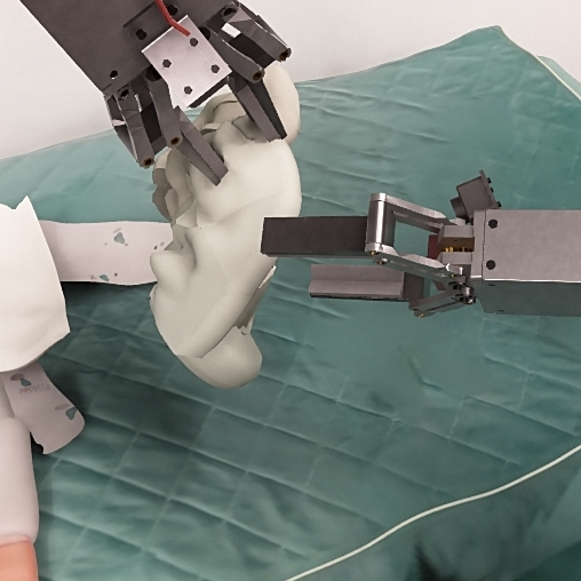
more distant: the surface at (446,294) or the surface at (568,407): The surface at (568,407).
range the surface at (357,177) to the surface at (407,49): 28.9 cm.
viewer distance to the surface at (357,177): 98.9 cm.
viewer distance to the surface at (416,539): 73.4 cm.
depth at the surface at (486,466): 76.2 cm.
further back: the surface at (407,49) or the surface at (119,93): The surface at (407,49).
